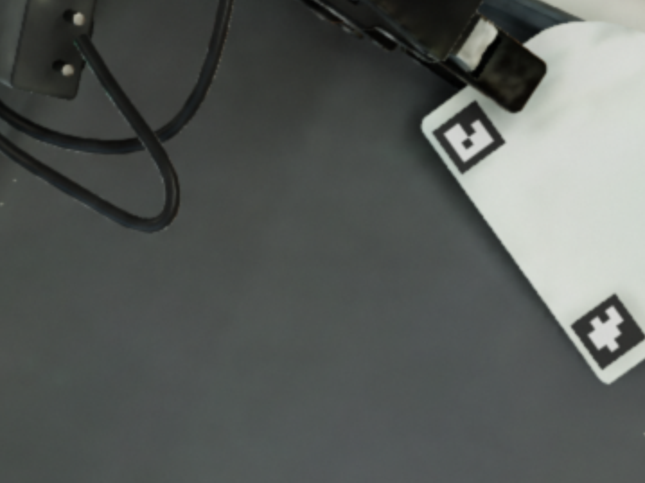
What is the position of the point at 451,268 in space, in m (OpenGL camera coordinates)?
(0.046, -0.010, -1.012)

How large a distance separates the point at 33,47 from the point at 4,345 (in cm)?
17.1

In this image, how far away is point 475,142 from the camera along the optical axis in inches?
39.87

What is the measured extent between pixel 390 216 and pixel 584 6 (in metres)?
0.11

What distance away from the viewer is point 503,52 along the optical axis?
3.249ft

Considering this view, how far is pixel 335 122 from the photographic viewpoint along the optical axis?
1.04 m

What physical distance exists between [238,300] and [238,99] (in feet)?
0.26

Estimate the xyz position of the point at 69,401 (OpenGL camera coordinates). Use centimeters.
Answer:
(-9.0, -5.7, -100.6)

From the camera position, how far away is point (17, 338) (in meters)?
1.02

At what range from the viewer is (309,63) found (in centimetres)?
104.6

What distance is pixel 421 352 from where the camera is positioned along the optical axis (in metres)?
1.00

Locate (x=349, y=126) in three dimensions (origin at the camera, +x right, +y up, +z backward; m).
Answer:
(0.010, 0.042, -1.035)

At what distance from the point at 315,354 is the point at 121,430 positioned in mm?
74

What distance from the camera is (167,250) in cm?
102.4

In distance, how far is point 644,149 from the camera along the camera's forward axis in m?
1.00

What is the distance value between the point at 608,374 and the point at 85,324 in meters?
0.19

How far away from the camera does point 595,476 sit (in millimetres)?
979

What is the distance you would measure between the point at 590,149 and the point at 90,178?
0.602 ft
